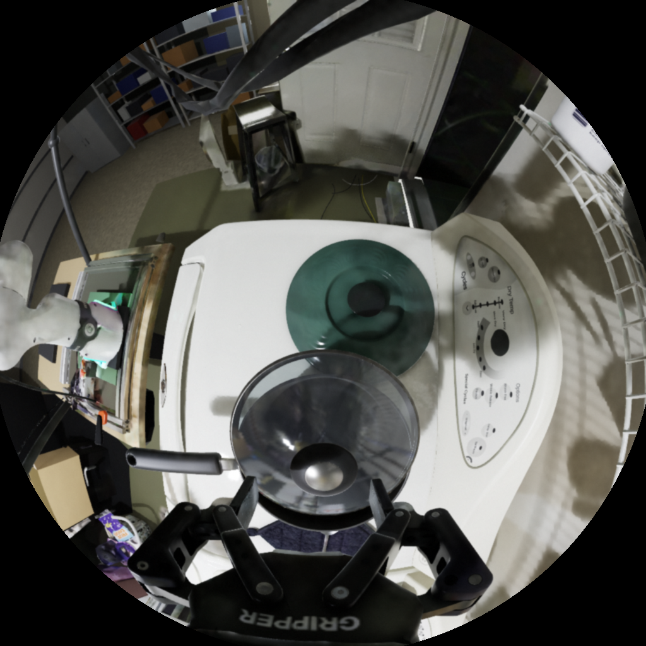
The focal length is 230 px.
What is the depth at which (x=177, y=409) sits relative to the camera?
1.134ft

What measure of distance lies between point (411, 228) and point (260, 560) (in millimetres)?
474

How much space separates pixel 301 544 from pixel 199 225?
1.863 m

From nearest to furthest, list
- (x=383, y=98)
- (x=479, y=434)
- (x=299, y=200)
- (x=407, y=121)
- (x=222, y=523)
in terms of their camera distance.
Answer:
(x=222, y=523), (x=479, y=434), (x=383, y=98), (x=407, y=121), (x=299, y=200)

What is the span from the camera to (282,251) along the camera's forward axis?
383 mm

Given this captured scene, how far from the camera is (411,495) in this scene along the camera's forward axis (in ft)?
0.938

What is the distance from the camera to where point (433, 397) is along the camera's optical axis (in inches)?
12.76

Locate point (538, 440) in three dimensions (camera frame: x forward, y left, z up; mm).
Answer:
(182, -291, -158)

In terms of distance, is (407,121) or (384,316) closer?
(384,316)

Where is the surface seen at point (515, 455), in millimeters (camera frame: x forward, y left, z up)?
(182, -243, -167)

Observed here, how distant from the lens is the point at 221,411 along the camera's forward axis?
1.062ft

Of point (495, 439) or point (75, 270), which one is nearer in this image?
point (495, 439)

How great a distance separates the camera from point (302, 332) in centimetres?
33.9

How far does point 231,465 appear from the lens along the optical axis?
0.206 meters

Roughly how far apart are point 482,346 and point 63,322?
0.761 meters

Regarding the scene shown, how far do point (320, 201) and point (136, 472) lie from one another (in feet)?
7.977

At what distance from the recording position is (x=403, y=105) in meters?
0.797

